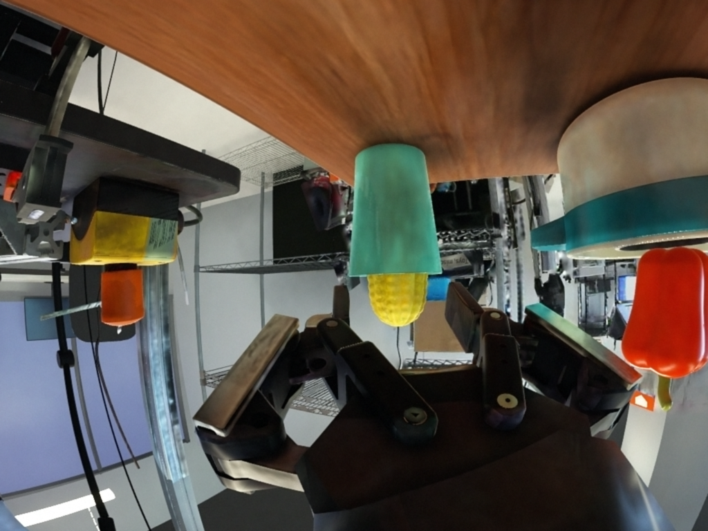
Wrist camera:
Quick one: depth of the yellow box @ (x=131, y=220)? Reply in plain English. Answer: Estimated at 18.7 centimeters.
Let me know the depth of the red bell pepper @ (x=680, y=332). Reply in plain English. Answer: Somewhere near 7.8 centimeters.
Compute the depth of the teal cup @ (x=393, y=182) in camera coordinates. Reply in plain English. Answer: Around 14.9 centimeters.
